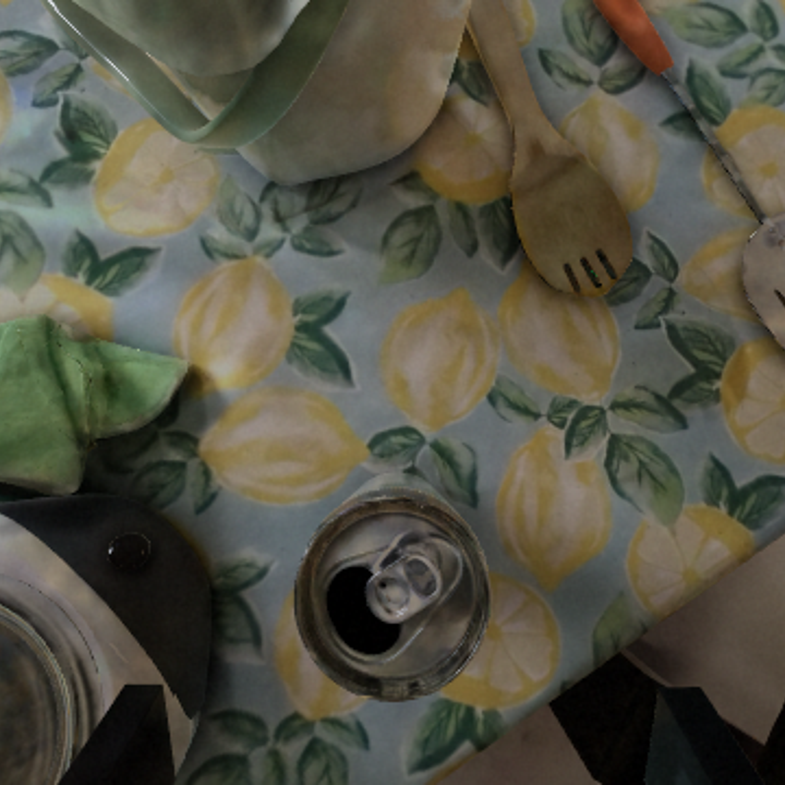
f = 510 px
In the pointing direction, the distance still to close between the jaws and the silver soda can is 5.3 cm.
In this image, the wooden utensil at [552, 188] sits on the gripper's right.
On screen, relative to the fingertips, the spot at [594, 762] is lower.
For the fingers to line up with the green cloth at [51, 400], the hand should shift 18.1 cm left.
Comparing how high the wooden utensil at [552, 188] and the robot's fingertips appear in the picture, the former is higher.
